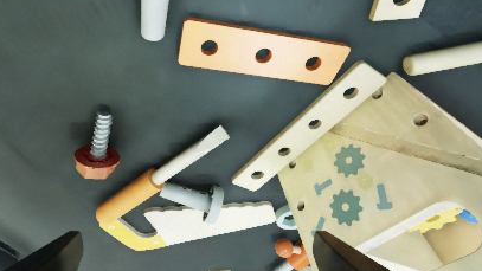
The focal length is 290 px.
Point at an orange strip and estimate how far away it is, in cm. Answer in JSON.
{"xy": [281, 62], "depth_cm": 19.2}
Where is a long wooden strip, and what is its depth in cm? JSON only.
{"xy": [291, 137], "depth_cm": 23.7}
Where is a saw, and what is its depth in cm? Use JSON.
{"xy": [188, 226], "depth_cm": 30.8}
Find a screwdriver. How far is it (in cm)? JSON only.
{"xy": [127, 201], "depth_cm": 25.2}
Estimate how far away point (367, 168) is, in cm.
19.6
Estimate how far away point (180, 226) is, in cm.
30.7
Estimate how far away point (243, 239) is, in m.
0.34
